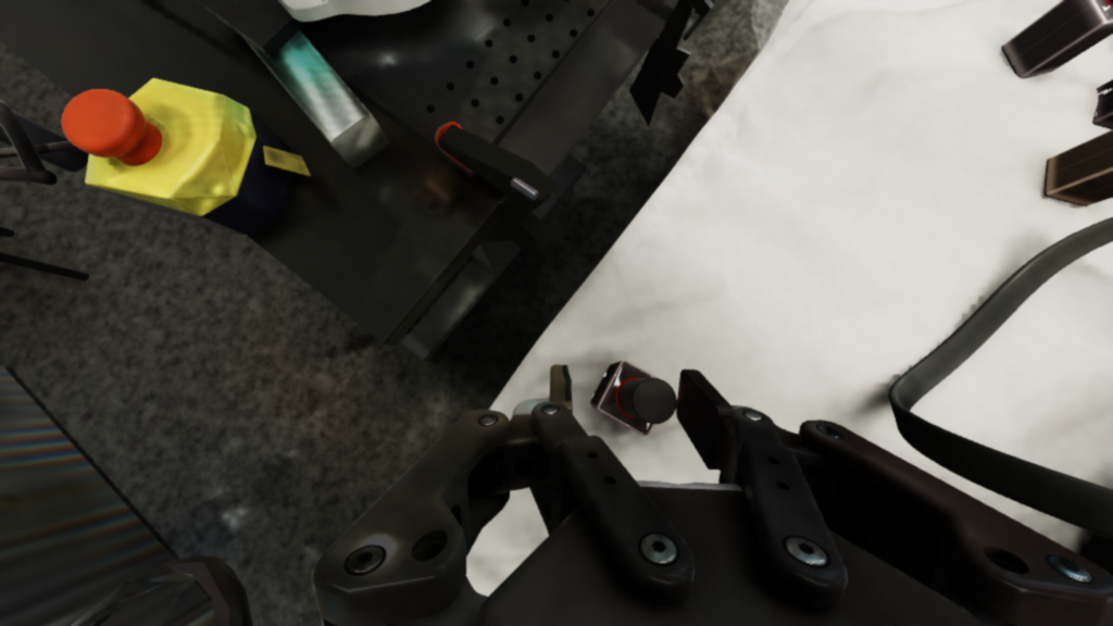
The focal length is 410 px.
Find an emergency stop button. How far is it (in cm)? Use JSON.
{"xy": [170, 147], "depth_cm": 26.7}
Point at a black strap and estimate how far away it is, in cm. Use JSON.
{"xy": [996, 464], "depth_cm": 15.0}
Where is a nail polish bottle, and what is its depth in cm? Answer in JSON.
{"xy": [1058, 37], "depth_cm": 24.2}
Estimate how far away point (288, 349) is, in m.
1.020
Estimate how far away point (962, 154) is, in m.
0.257
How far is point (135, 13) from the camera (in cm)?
36.4
